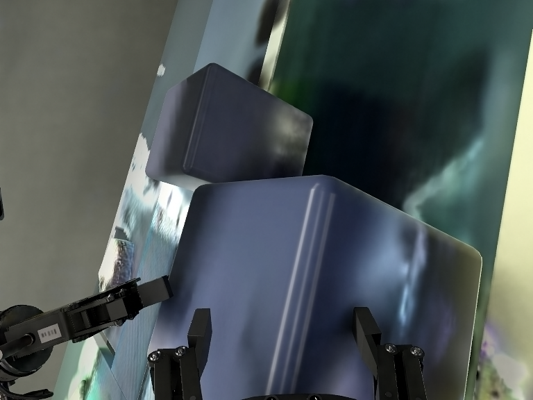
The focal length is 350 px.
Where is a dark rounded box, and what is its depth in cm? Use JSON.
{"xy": [225, 144], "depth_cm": 45.1}
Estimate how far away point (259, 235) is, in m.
0.200
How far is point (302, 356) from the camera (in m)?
0.161
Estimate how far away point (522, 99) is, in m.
0.316
